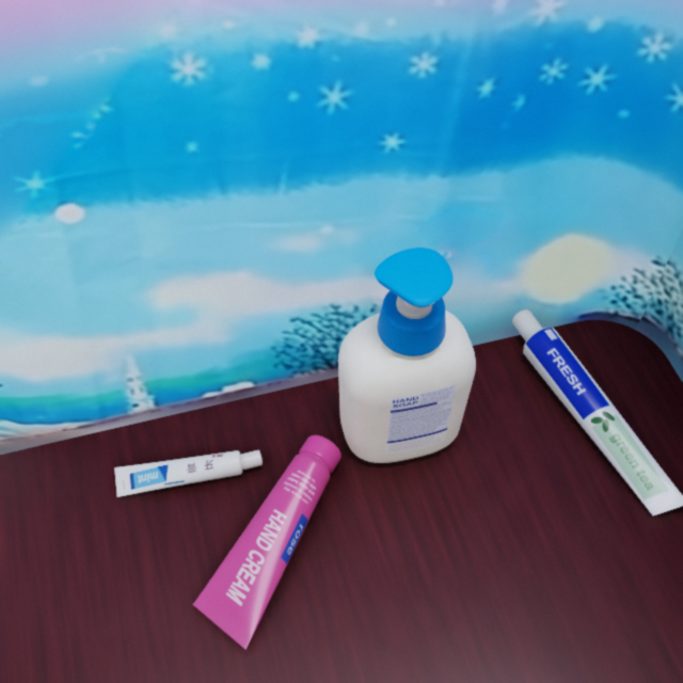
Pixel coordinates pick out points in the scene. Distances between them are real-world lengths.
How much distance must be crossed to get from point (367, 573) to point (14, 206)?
0.330m

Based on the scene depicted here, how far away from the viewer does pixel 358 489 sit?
0.648 meters

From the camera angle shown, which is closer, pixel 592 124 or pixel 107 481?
pixel 592 124

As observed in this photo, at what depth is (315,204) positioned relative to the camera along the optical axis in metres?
0.573

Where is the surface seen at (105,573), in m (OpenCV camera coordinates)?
(-0.162, 0.159, 0.608)

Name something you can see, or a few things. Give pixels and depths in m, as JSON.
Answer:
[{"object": "white toothpaste tube", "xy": [206, 463], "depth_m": 0.642}, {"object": "pink tube", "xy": [239, 582], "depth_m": 0.596}, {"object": "white pump bottle", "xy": [386, 414], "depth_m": 0.594}]

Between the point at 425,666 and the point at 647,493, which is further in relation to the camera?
the point at 647,493

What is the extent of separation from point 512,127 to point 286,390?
0.874ft

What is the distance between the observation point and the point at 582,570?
61.3cm

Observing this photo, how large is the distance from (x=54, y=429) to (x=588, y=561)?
1.361ft

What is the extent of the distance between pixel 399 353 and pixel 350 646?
19.5cm

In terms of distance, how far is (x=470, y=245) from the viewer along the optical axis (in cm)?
64.3

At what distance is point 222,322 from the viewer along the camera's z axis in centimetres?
64.5

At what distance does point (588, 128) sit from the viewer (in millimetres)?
591

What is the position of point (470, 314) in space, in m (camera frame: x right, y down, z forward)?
(0.104, -0.022, 0.717)

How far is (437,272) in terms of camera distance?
1.711 feet

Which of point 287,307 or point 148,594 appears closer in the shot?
point 148,594

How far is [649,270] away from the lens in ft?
2.262
